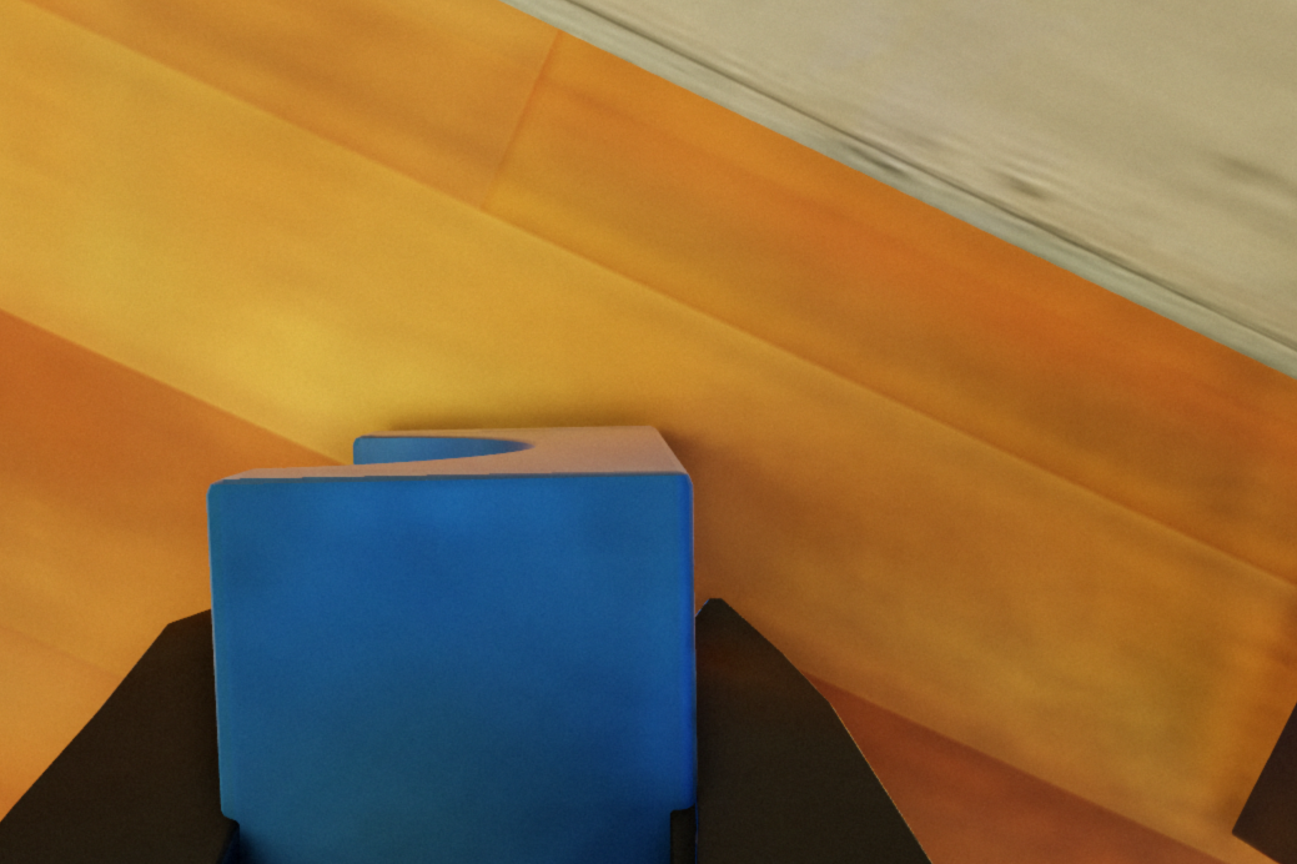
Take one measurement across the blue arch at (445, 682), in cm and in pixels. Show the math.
Real size ~ 2.9 cm
Edges: (214, 688), (695, 677)
Size in pixels = sqrt((695 - 214)**2 + (688 - 677)**2) = 481 px
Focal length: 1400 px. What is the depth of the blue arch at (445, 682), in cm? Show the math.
Depth = focal length * real size / size in pixels = 1400 * 2.9 / 481 = 8.4 cm
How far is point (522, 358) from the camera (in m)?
0.144
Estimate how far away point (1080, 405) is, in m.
0.145
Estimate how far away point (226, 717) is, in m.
0.085
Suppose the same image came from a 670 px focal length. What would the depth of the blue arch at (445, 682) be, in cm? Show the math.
Depth = focal length * real size / size in pixels = 670 * 2.9 / 481 = 4.0 cm
